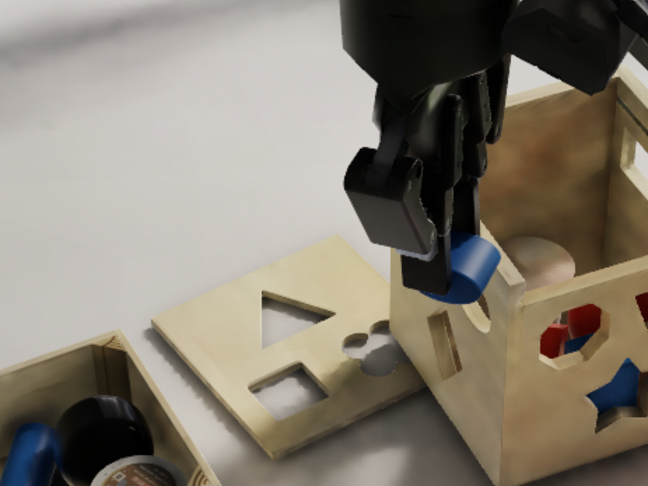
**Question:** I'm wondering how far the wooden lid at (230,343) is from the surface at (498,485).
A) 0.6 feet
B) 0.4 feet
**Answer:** A

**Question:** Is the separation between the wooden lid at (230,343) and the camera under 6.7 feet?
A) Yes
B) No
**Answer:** A

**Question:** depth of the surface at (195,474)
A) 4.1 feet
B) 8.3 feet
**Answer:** A

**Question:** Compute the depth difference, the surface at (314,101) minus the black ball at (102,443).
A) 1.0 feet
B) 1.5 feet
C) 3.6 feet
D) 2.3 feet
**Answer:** A

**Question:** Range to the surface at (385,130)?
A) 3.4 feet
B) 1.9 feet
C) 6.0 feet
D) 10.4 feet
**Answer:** A

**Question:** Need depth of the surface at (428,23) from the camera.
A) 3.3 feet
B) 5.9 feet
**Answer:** A

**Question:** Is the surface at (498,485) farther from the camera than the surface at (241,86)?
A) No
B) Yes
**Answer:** A

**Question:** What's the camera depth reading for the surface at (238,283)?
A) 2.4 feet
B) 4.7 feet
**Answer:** B

